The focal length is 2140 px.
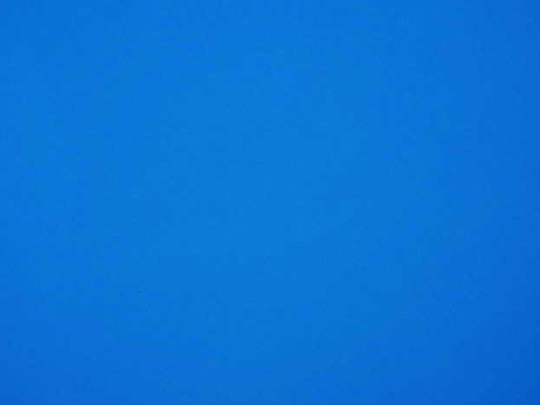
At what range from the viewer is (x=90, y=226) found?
39.8 centimetres

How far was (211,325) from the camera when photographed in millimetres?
398

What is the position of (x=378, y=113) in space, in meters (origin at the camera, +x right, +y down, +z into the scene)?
(0.019, -0.016, 0.383)

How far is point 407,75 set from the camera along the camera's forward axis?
381 millimetres

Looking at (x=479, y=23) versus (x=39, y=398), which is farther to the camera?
(x=39, y=398)

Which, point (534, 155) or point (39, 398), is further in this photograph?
point (39, 398)

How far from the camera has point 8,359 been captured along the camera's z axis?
407 mm

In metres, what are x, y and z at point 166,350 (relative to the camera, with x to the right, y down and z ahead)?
(-0.019, 0.028, 0.400)

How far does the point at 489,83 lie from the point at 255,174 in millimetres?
46

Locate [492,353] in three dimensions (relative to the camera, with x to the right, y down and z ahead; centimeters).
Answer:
(4.0, 2.7, 38.8)

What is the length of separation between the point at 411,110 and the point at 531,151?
22mm

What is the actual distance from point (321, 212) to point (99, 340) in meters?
0.05

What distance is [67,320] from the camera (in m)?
0.40

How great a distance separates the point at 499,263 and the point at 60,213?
82 mm

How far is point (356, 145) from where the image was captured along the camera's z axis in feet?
1.26

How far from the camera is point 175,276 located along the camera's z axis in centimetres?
39.7

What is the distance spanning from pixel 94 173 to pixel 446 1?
7.3cm

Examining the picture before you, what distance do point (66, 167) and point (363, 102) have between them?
57 mm

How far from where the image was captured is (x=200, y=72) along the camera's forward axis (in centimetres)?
38.8

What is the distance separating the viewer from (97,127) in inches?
15.49
